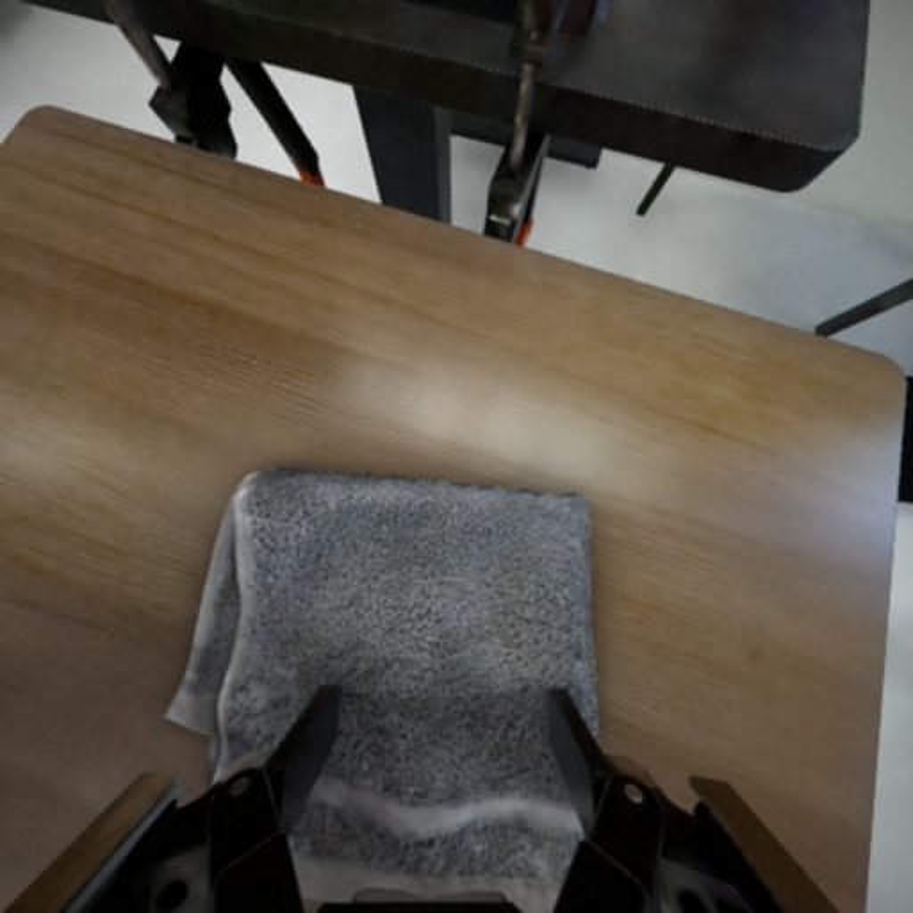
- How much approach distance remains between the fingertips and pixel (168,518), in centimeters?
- roughly 2 cm
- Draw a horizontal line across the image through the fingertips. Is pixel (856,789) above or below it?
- below
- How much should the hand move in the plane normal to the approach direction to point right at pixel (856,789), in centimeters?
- right 20 cm and down 5 cm
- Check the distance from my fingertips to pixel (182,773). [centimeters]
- roughly 14 cm
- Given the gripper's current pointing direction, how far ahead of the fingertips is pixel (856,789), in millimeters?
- roughly 16 mm
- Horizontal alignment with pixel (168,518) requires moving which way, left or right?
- left
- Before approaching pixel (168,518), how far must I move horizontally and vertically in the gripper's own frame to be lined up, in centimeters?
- left 16 cm and up 8 cm
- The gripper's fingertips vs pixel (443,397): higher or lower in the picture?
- lower
